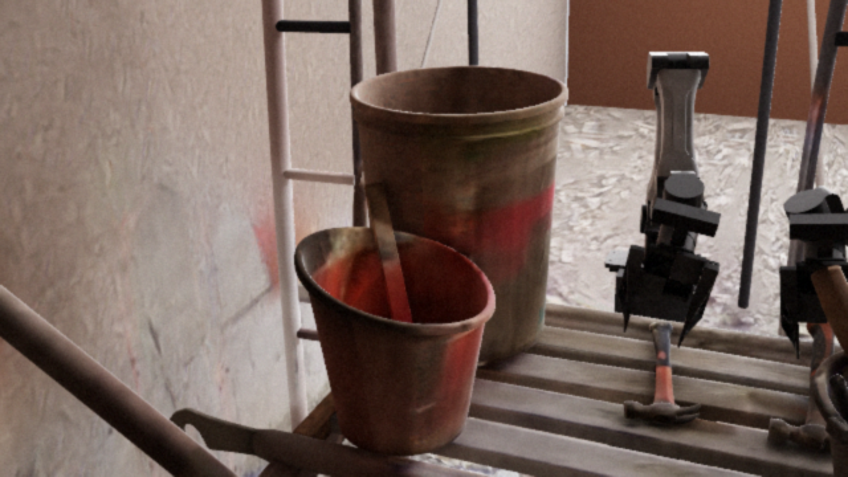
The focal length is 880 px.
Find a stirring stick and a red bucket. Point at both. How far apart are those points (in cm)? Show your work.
Stirring stick: at (380, 240), depth ≈ 121.7 cm
Red bucket: at (387, 404), depth ≈ 107.0 cm
Gap in the image plane ≈ 19.9 cm
Depth gap = 121.7 - 107.0 = 14.7 cm
Distance = sqrt(gap in the image plane^2 + depth gap^2) = sqrt(19.9^2 + 14.7^2) = 24.7 cm
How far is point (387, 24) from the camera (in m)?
1.624
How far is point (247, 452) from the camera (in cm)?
120.2
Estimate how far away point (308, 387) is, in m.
2.798
